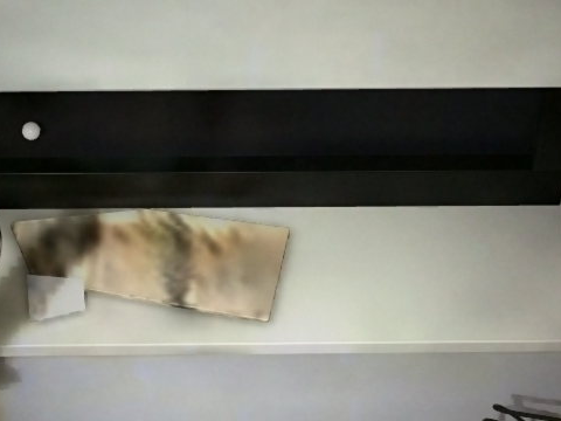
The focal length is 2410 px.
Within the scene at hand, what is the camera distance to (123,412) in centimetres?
241.4

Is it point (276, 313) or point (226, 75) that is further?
point (276, 313)

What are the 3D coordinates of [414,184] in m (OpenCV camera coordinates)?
(0.131, -0.026, 2.353)

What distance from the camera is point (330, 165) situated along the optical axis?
2.34 m

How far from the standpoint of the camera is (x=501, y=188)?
236.5cm

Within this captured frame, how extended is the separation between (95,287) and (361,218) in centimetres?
27.4

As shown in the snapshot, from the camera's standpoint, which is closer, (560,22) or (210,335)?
(560,22)

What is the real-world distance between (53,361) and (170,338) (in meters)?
0.13

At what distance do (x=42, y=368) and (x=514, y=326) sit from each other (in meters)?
0.46

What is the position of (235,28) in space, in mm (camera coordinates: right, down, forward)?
(-39, -158, 2094)

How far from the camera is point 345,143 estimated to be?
2.33 metres

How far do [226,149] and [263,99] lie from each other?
3.33 inches

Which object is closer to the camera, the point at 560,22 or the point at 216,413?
the point at 560,22

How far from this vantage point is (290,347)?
7.531 ft

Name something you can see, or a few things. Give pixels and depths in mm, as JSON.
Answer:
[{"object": "flat tan slab", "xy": [73, 250], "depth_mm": 2334}]

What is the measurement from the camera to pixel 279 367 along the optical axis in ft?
7.72

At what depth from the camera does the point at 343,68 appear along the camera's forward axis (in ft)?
7.04

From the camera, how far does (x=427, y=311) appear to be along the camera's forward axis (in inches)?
91.15
